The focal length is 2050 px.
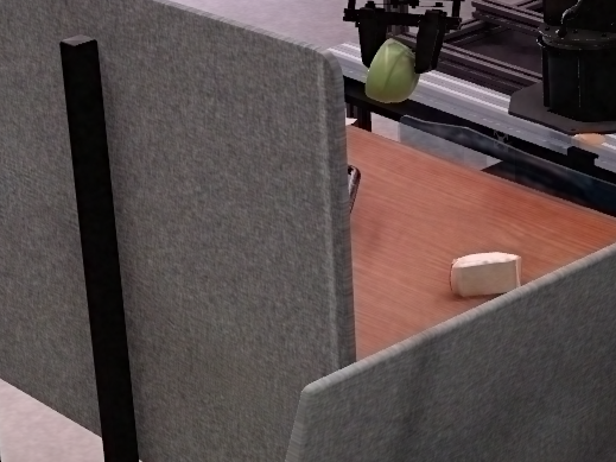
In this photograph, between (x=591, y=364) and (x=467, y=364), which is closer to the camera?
(x=467, y=364)

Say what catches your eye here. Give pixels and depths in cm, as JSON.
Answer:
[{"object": "halved green vegetable", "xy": [389, 68], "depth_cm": 164.3}]

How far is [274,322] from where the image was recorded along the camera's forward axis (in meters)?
1.42

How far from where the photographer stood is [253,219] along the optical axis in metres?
1.40

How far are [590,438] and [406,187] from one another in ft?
1.37

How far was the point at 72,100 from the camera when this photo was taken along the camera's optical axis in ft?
4.88

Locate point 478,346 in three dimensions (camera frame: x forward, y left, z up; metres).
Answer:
(1.267, -0.105, -0.071)

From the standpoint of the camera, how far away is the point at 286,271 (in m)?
1.39

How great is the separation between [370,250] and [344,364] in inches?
12.79

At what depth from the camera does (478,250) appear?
5.511 ft

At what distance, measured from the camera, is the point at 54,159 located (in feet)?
5.17

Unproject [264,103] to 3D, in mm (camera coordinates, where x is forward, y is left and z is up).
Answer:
(1352, 29, 83)

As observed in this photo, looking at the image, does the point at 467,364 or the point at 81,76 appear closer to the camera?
the point at 467,364

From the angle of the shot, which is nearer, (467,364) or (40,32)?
(467,364)

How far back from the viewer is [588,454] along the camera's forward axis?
4.774 ft

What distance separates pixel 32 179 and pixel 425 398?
47.9cm

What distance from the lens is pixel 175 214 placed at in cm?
147.3

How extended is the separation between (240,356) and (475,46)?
83.6 centimetres
